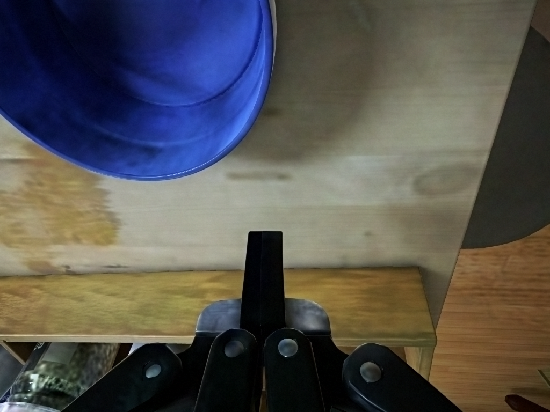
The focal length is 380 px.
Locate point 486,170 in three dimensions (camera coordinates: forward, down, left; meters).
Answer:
(0.516, -0.047, -0.286)

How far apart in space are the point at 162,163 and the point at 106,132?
32mm

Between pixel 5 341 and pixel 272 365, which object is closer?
pixel 272 365

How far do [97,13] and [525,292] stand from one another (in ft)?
6.012

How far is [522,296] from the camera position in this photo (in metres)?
1.581

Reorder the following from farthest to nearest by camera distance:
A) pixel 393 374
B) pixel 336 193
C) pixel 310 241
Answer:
pixel 310 241 > pixel 336 193 > pixel 393 374

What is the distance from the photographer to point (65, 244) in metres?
0.258

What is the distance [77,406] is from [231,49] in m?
0.138

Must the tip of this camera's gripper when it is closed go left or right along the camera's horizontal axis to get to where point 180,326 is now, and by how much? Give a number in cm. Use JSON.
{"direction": "left", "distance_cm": 5.3}

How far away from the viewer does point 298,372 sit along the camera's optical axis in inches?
3.40

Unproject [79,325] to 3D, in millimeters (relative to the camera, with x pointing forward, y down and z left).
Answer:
(238, 74, 121)

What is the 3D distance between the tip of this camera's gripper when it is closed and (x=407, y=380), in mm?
63

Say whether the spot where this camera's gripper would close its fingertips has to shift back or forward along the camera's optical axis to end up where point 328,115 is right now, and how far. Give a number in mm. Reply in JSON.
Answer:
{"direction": "forward", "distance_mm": 46}

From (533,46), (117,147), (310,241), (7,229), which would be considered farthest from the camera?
(533,46)

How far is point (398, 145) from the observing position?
0.186m

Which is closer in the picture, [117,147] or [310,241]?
[117,147]

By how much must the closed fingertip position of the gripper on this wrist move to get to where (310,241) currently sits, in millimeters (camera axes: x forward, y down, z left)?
(99, 6, -25)

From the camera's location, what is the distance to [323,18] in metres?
0.154

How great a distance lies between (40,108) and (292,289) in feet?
0.527

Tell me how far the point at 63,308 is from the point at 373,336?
0.197 m

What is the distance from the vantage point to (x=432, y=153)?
187 mm

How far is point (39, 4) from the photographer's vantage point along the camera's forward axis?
15.5cm

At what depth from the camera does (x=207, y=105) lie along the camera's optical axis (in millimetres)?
179

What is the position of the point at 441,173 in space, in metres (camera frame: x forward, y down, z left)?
(0.194, -0.016, -0.084)

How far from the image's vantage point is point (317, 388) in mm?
84

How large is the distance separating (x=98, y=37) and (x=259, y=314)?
0.139 m

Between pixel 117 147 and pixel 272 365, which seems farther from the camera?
pixel 117 147
